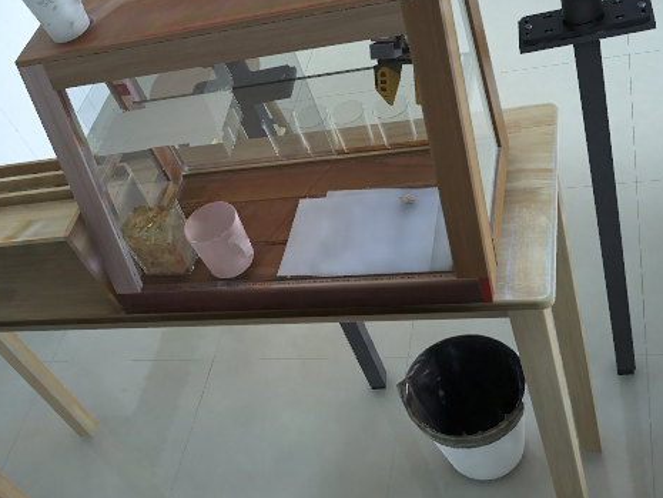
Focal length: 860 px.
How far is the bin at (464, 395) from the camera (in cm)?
196.0
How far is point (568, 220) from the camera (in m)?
2.473
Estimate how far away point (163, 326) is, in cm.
140.8
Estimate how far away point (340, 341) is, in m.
2.460
